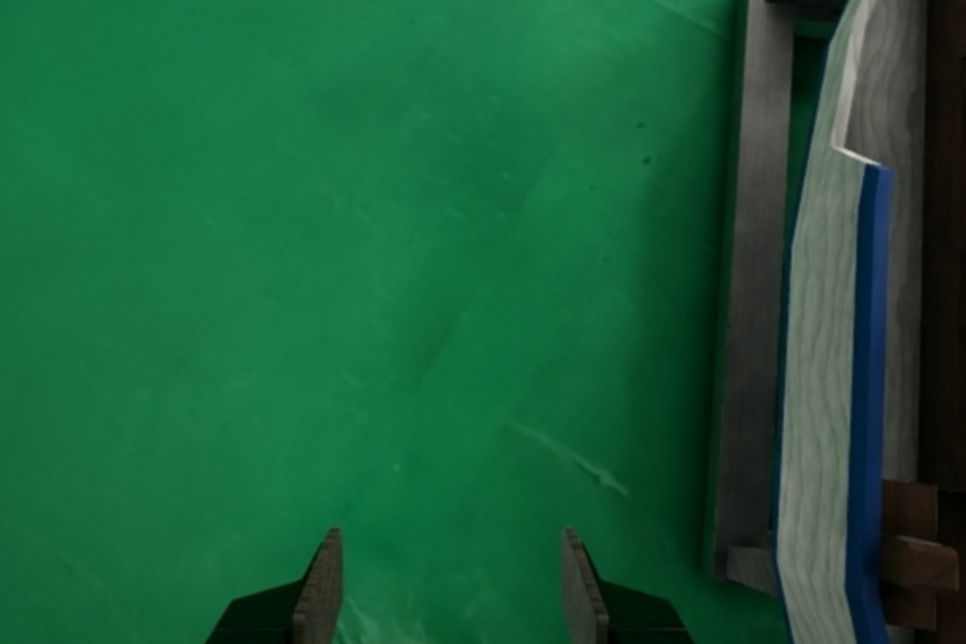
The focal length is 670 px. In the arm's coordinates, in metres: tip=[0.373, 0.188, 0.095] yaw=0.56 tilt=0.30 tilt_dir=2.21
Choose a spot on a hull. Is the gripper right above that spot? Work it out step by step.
Hull: at (852, 416)
Where the gripper would land: (461, 504)
Error right in the picture ≈ 0.099 m
Error up in the picture ≈ 0.034 m
Picture right, in the arm's axes = (cos(yaw), sin(yaw)) = (cos(0.56), sin(0.56)) = (0.847, 0.531)
Picture up, in the arm's axes = (-sin(yaw), cos(yaw)) = (-0.531, 0.847)
Move = error right × picture right + error up × picture up = 0.099 × (0.847, 0.531) + 0.034 × (-0.531, 0.847) = (0.066, 0.081) m
Goal = tip + move = (0.373, 0.188) + (0.066, 0.081) = (0.439, 0.269) m
Distance to move = √(0.066² + 0.081²) = 0.104 m
Lined up (within 0.02 m)? 0.104 ≥ 0.02, so no
